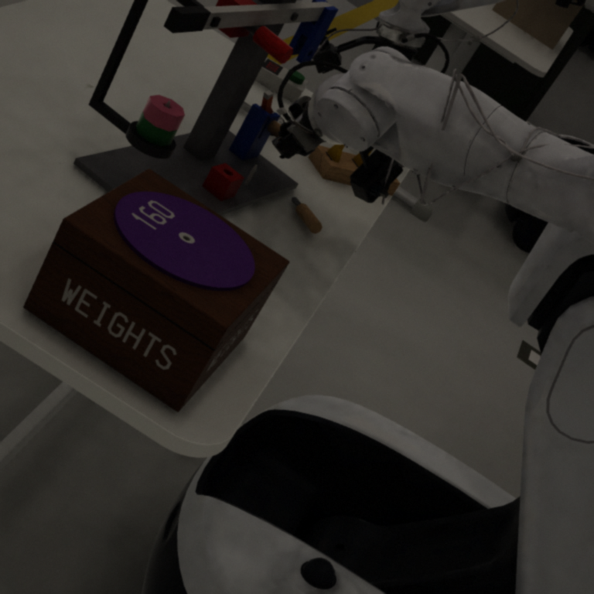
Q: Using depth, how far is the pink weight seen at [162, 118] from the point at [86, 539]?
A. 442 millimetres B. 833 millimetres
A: B. 833 millimetres
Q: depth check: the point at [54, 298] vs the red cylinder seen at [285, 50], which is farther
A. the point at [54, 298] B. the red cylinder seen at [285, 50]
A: B. the red cylinder seen at [285, 50]
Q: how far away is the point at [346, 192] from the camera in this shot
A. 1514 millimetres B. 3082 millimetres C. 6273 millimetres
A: A. 1514 millimetres
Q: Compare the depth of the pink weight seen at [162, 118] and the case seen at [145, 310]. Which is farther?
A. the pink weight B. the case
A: A. the pink weight
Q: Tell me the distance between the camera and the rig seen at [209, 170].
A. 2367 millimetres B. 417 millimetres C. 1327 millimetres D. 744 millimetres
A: C. 1327 millimetres
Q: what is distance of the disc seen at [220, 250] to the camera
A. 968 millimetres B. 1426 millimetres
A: A. 968 millimetres
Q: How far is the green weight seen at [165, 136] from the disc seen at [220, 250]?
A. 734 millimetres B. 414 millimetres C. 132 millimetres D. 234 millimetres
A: D. 234 millimetres
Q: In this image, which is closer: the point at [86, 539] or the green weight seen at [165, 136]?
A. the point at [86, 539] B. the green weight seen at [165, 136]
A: B. the green weight seen at [165, 136]
